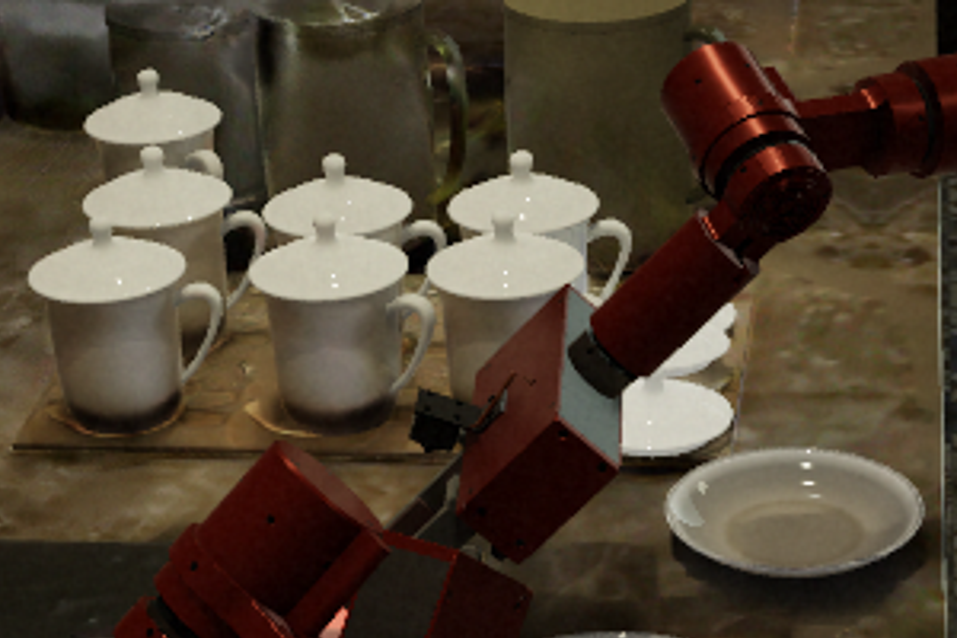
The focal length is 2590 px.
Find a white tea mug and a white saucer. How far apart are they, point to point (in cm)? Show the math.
White tea mug: at (339, 352), depth: about 157.7 cm
White saucer: at (808, 524), depth: about 149.3 cm
Difference across the image: about 29.8 cm
Depth difference = 157.7 - 149.3 = 8.4 cm
Distance = sqrt(difference across the image^2 + depth difference^2) = sqrt(29.8^2 + 8.4^2) = 31.0 cm
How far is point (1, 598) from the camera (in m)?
1.448
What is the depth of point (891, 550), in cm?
142.8
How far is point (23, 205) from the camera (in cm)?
199.2
